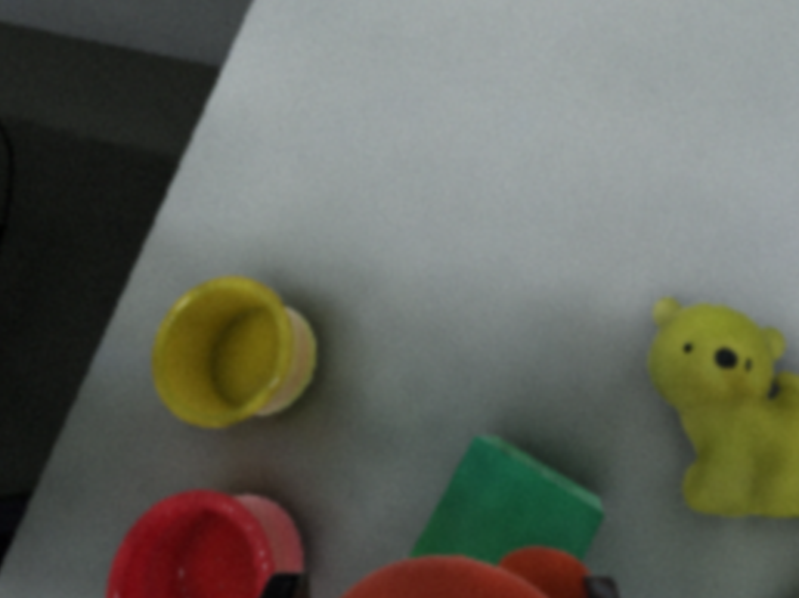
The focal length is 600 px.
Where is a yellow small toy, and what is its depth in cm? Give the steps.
Location: (732, 426)
Opposite edges: (741, 313), (751, 513)
Apparent size = √((751 - 741)² + (513 - 313)²) = 200 px
Real size ≈ 7.4 cm
Depth = focal length · real size / apparent size = 600 · 7.4 / 200 = 22.2 cm
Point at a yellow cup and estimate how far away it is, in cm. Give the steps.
Location: (240, 320)
Opposite edges: (211, 279), (250, 417)
Apparent size = √((250 - 211)² + (417 - 279)²) = 143 px
Real size ≈ 6.4 cm
Depth = focal length · real size / apparent size = 600 · 6.4 / 143 = 26.9 cm
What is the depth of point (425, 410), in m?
0.278
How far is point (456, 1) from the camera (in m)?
0.339
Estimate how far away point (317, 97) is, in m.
0.334
